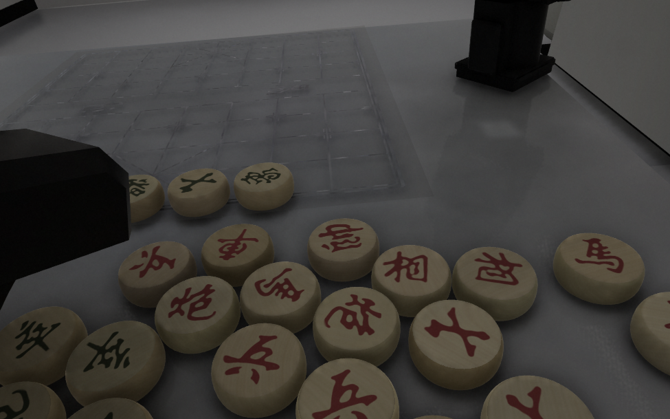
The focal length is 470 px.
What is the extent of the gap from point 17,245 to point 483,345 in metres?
0.152

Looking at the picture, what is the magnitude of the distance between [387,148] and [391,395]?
0.650 ft

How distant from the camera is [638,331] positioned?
0.590ft

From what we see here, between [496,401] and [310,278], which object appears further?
[310,278]

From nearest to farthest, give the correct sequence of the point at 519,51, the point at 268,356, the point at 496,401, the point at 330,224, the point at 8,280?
1. the point at 8,280
2. the point at 496,401
3. the point at 268,356
4. the point at 330,224
5. the point at 519,51

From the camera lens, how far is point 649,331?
17.5cm

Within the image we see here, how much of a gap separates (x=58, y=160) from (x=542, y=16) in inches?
14.89

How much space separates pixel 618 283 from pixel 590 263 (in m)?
0.014

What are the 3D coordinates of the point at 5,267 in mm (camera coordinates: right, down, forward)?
(-76, 14, 108)

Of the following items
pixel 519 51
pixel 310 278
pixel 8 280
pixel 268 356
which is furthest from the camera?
pixel 519 51

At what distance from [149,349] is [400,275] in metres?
0.109

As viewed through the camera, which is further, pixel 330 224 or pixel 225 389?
pixel 330 224

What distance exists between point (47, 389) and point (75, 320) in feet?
0.109

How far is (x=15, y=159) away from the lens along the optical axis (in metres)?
0.110

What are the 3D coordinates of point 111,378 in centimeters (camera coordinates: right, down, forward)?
(-8.4, 6.3, 17.6)

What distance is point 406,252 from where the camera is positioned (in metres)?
0.220

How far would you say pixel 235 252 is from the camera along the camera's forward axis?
0.230 metres

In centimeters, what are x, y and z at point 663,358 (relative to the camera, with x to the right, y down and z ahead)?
(12.1, 5.5, 17.0)

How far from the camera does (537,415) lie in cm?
15.1

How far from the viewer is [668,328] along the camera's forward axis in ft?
0.572

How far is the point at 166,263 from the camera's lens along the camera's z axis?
0.228 metres

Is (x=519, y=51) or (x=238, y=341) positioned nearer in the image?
(x=238, y=341)

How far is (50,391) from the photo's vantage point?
17.5cm
